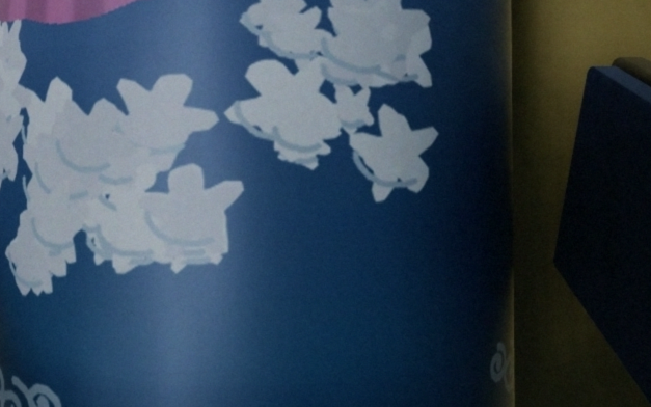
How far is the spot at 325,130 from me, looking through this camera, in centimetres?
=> It's roughly 6.2 centimetres from the lens.
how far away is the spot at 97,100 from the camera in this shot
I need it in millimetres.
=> Somewhere near 63 millimetres.
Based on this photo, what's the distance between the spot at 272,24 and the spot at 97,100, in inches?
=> That's roughly 0.7 inches.
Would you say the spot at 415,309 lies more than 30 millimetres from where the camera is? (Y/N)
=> Y
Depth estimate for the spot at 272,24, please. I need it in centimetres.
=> 6.1 centimetres or so.
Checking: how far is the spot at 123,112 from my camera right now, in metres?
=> Roughly 0.062 metres from the viewpoint.
